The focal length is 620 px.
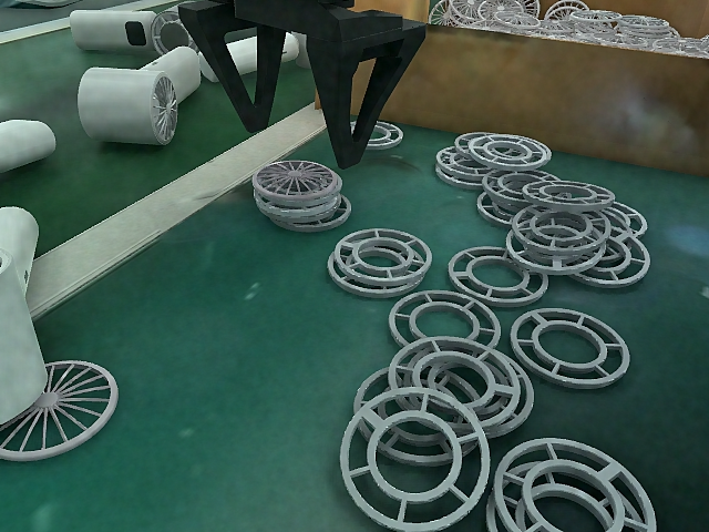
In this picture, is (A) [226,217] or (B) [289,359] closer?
(B) [289,359]

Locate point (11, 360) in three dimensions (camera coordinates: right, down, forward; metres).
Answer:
(-0.125, 0.035, 0.225)

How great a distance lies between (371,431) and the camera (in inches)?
9.48

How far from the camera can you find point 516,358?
0.278 meters

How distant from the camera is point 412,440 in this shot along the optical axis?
232mm

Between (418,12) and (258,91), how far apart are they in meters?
0.443

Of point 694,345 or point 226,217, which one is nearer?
point 694,345

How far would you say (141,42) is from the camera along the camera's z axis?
666 millimetres

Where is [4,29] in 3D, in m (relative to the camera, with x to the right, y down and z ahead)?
(-0.426, -0.288, 0.752)

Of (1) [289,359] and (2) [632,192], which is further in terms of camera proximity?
(2) [632,192]

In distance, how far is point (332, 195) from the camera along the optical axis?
14.53 inches

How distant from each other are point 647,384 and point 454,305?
0.091m

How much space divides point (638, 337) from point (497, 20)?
48.2 centimetres

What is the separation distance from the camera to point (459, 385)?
0.259 meters

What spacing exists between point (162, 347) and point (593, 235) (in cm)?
23.6

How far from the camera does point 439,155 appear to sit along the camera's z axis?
442 mm

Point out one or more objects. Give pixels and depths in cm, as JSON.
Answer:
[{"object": "white ring", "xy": [318, 228], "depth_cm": 36.4}, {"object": "white cover", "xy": [47, 406], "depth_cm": 23.9}, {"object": "white fan", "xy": [116, 109], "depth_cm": 44.1}]

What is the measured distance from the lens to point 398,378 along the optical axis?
259 mm
